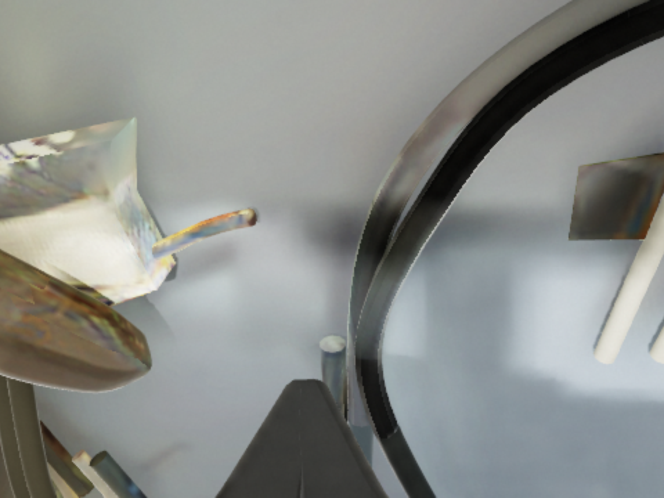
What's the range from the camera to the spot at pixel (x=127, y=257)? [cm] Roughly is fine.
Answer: 12
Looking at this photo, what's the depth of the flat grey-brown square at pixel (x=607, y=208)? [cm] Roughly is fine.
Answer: 10
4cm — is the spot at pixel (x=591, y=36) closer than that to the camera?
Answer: no
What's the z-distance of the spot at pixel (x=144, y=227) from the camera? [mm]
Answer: 121
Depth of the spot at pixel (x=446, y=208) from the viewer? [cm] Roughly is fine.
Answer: 10
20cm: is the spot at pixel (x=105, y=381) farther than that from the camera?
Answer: no
